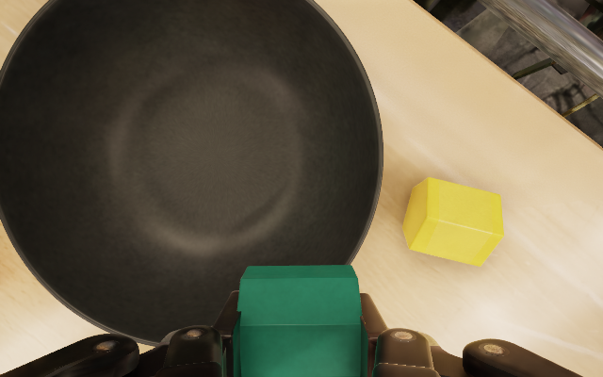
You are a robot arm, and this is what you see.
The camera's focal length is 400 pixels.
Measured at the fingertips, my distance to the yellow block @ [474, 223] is four inches.
